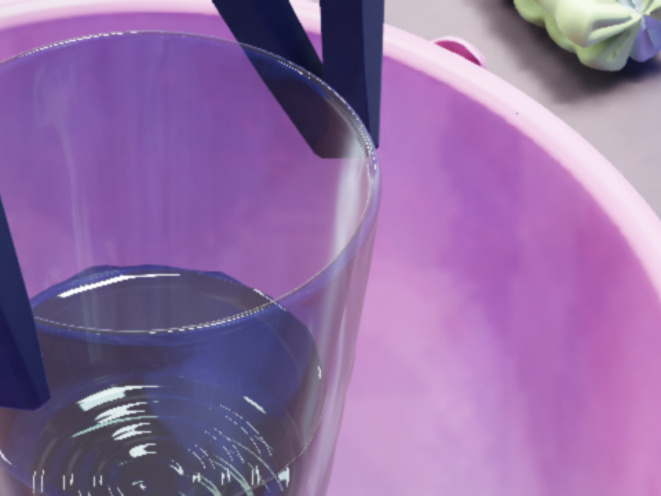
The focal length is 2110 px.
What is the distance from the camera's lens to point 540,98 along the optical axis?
0.719 m

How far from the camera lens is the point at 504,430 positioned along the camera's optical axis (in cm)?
46.7

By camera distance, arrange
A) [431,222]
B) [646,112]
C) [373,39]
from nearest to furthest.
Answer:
[373,39] → [431,222] → [646,112]

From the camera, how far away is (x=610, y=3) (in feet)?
2.299

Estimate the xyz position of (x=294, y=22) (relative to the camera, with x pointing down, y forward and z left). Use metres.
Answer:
(-0.041, 0.381, 0.007)

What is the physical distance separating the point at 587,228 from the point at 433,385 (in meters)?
0.074

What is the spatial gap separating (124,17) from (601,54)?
0.963 ft

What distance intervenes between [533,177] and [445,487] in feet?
0.305

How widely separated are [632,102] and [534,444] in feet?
0.940

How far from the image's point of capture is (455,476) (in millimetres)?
488

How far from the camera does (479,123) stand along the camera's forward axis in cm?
44.0

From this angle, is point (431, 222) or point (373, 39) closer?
point (373, 39)

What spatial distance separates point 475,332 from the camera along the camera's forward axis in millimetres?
465

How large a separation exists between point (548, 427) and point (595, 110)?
0.928 feet

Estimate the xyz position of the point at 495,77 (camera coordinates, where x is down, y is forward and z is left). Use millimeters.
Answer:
(-35, 440, -34)

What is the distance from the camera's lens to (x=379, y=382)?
0.494 metres

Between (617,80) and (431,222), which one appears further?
(617,80)

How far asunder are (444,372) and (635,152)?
0.803 feet

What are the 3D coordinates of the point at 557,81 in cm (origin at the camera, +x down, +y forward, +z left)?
(-5.7, 72.6, -7.8)

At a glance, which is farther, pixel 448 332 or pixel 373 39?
pixel 448 332

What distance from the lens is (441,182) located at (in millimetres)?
454

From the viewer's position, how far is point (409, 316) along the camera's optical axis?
47.8 cm

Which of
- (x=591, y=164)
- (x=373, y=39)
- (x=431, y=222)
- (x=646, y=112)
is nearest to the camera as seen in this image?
(x=373, y=39)
